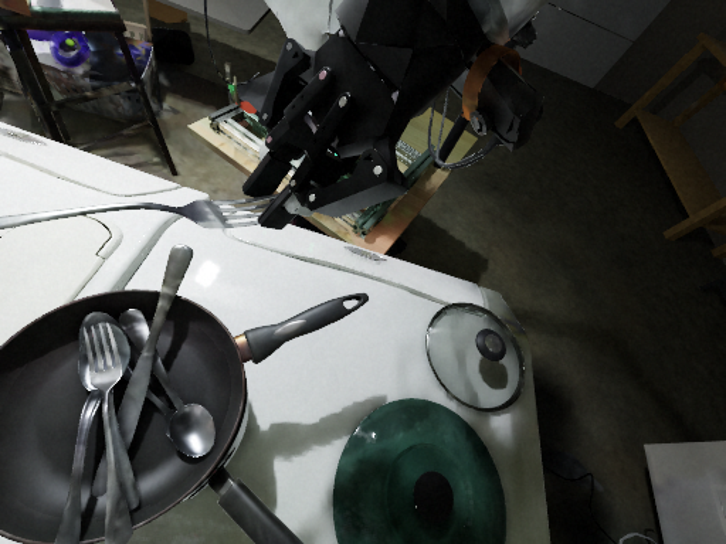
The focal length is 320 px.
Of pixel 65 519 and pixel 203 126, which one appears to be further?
pixel 203 126

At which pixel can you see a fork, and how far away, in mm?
(203, 216), 214 mm

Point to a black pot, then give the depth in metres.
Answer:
(234, 490), 0.283 metres

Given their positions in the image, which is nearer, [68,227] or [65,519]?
[65,519]

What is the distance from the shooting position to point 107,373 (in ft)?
0.95

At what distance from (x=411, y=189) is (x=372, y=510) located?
76.8 centimetres

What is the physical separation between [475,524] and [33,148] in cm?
94.2

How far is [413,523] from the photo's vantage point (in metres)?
0.39

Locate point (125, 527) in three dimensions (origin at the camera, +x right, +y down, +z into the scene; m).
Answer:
(-0.181, 0.195, 0.241)

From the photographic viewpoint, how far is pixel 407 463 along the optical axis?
0.42 metres

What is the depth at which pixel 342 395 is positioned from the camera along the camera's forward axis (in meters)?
0.46

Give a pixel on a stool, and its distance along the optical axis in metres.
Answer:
[53, 121], 1.237 metres

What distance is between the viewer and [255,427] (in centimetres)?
41.4

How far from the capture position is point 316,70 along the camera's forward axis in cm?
20.2

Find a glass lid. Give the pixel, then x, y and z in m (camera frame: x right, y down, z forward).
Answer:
[460, 349], at (0.159, 0.127, 0.519)

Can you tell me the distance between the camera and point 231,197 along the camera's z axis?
5.587 feet

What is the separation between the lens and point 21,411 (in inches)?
10.54

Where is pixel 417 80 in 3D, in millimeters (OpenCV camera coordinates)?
(28, -100, 164)

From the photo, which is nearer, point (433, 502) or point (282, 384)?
point (433, 502)

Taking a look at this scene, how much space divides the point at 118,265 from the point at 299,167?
0.42 meters

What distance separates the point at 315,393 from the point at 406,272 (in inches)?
12.44

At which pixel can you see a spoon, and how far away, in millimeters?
[196,422], 306 millimeters
